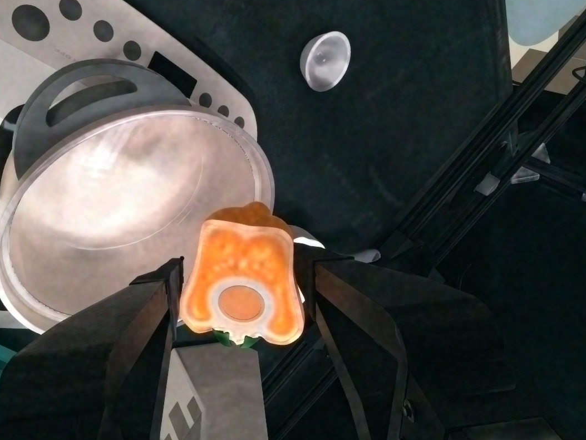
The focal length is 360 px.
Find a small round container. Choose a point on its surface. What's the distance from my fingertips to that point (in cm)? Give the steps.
Where the fingertips would meet: pixel (234, 255), depth ≈ 14.6 cm
Small round container: pixel (321, 56), depth ≈ 25.5 cm
Forward = object depth - fingertip depth = 25.5 - 14.6 = 10.9 cm
Right of the fingertips ≈ 6.0 cm
Down from the fingertips ≈ -12.2 cm
Total distance = √(forward² + right² + down²) = √(10.9² + 6.0² + (-12.2)²) = 17.4 cm
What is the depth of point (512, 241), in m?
0.565
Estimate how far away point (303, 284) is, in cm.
13.2
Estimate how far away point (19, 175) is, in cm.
10.9
